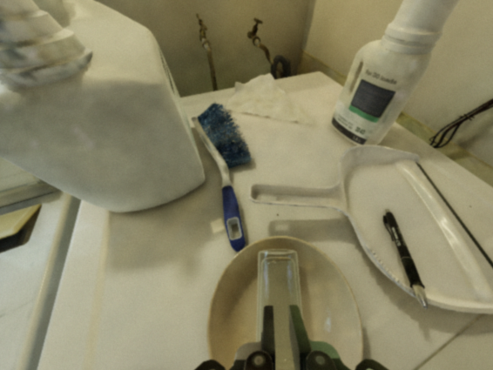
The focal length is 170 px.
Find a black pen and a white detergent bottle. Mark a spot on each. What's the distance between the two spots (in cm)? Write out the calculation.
Black pen: pixel (399, 241), depth: about 20.6 cm
White detergent bottle: pixel (382, 86), depth: about 27.0 cm
Offset in the image plane: about 23.1 cm
Depth offset = 27.0 - 20.6 = 6.4 cm
Total distance = sqrt(offset in the image plane^2 + depth offset^2) = sqrt(23.1^2 + 6.4^2) = 24.0 cm
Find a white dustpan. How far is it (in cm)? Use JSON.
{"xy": [449, 249], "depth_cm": 23.3}
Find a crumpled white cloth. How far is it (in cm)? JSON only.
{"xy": [247, 96], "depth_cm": 46.9}
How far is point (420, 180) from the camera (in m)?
0.293
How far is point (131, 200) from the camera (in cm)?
23.8
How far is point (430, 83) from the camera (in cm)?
41.7
